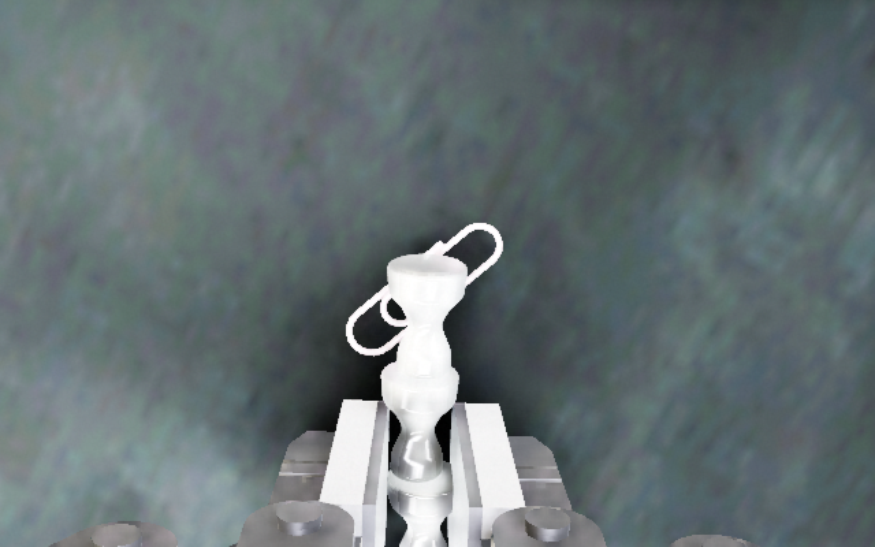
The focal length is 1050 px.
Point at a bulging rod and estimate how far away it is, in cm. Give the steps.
Pixel: (414, 460)
Edges: (382, 398), (455, 402)
Span in pixels = √((455 − 382)² + (402 − 398)²) = 73 px
Actual span ≈ 1.0 cm
Depth = focal length × actual span ÷ span in pixels = 1050 × 1.0 ÷ 73 = 14.4 cm
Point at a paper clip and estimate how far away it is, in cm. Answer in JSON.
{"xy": [398, 337], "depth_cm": 15.5}
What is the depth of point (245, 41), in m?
0.15
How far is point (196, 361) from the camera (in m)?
0.16
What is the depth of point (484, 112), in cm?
15.0
